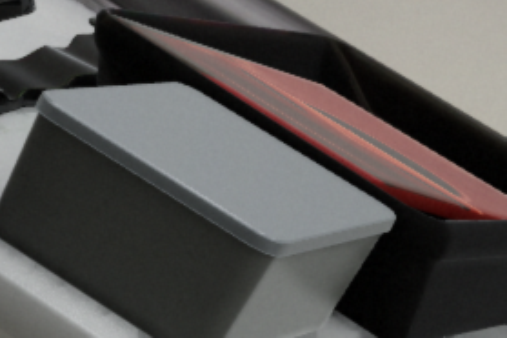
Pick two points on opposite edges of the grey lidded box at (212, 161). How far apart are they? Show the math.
Actual span ≈ 14.7 cm
Edge pixels: (91, 87), (343, 241)
Span in the image = √((343 − 91)² + (241 − 87)²) = 295 px
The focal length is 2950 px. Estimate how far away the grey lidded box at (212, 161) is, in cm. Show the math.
Depth = focal length × actual span / span in the image = 2950 × 14.7 / 295 = 147.0 cm
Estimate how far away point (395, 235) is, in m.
1.568
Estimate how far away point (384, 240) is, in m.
1.577
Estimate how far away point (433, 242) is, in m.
1.568
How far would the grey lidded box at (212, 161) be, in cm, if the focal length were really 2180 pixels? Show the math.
Depth = focal length × actual span / span in the image = 2180 × 14.7 / 295 = 108.6 cm
